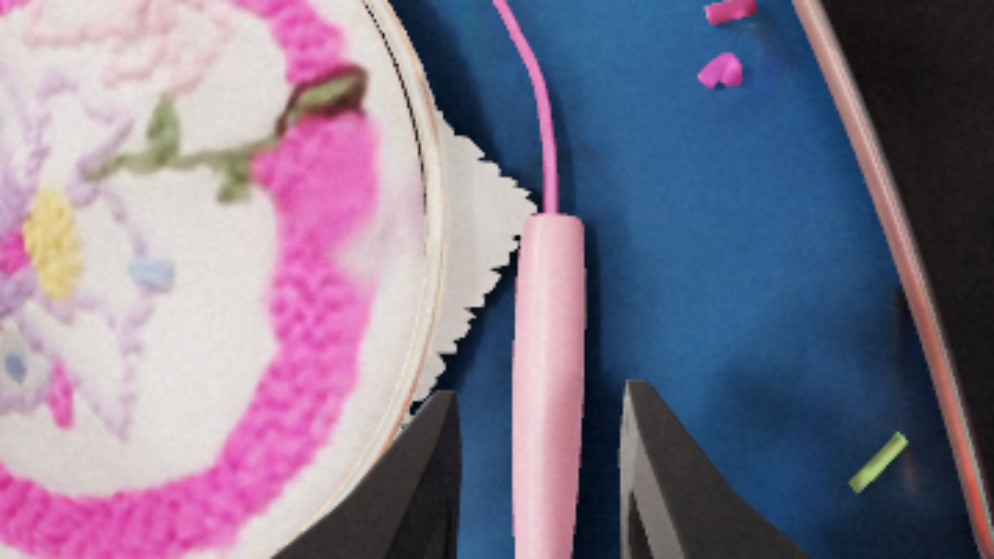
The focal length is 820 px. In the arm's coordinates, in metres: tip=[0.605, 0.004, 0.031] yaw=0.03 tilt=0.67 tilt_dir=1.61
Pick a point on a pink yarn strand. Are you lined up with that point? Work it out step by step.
Pink yarn strand: pixel (516, 31)
Going straight down, the gripper lands at: (544, 400)
Gap right in the image ≈ -0.006 m
Gap up in the image ≈ 0.074 m
Image right, in the arm's axes = (cos(yaw), sin(yaw)) = (cos(0.03), sin(0.03)) = (1.000, 0.030)
Image up, in the arm's axes = (-sin(yaw), cos(yaw)) = (-0.030, 1.000)
Move = gap right × image right + gap up × image up = -0.006 × (1.000, 0.030) + 0.074 × (-0.030, 1.000) = (-0.008, 0.074) m
New position = tip + move = (0.605, 0.004) + (-0.008, 0.074) = (0.597, 0.078) m
Distance to move = √((-0.008)² + 0.074²) = 0.074 m
Lined up (within 0.02 m)? 0.074 ≥ 0.02, so no
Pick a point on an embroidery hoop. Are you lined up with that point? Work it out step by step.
Embroidery hoop: pixel (256, 316)
Going straight down, the gripper lands at: (544, 400)
Gap right in the image ≈ -0.055 m
Gap up in the image ≈ 0.015 m
Image right, in the arm's axes = (cos(yaw), sin(yaw)) = (cos(0.03), sin(0.03)) = (1.000, 0.030)
Image up, in the arm's axes = (-sin(yaw), cos(yaw)) = (-0.030, 1.000)
Move = gap right × image right + gap up × image up = -0.055 × (1.000, 0.030) + 0.015 × (-0.030, 1.000) = (-0.055, 0.013) m
New position = tip + move = (0.605, 0.004) + (-0.055, 0.013) = (0.550, 0.017) m
Distance to move = √((-0.055)² + 0.013²) = 0.057 m
Lined up (within 0.02 m)? 0.057 ≥ 0.02, so no
